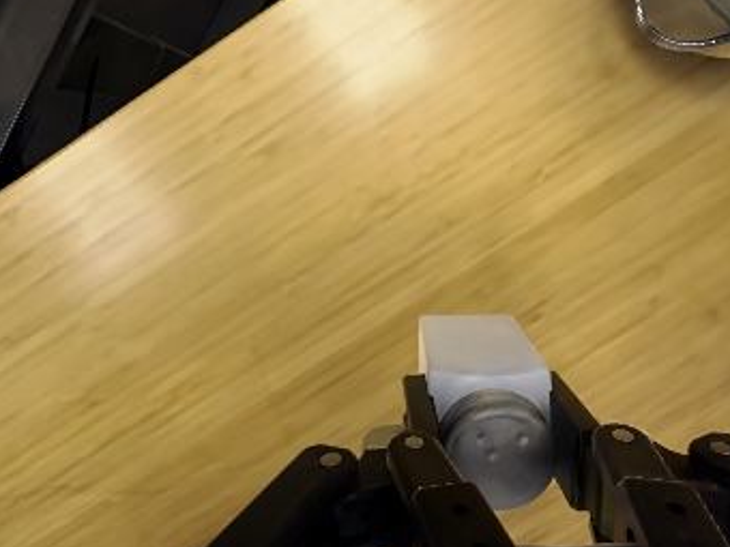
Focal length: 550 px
direct distance the spot at (544, 457)–the spot at (550, 226) (centimetres): 15.6
distance from camera to the spot at (426, 249) (centimetres): 27.2
depth reading for the spot at (550, 226) (centimetres): 27.1
measured depth of the spot at (643, 24) (centimetres): 20.8
the spot at (263, 39) camera depth (centimetres): 24.6
the spot at (643, 355) to the spot at (643, 24) dist (centimetres): 16.6
estimated depth of the spot at (643, 355) (centimetres): 29.0
